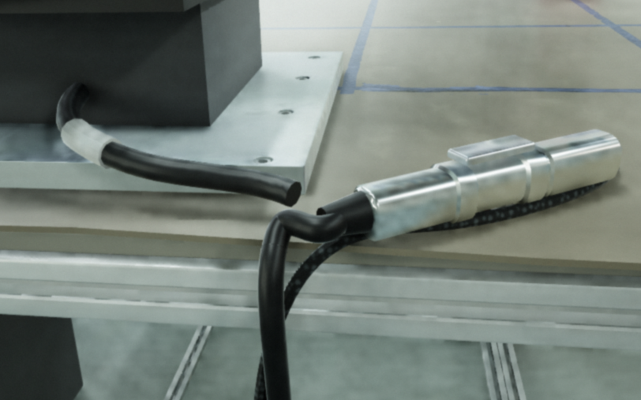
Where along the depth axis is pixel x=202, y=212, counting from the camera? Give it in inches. 12.1
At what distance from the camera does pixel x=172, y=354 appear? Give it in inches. 54.7
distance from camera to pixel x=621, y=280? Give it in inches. 11.0
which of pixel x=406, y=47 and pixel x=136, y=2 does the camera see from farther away pixel x=406, y=47
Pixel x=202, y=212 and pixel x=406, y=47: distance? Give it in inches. 14.4
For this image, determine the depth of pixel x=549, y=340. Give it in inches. 11.4
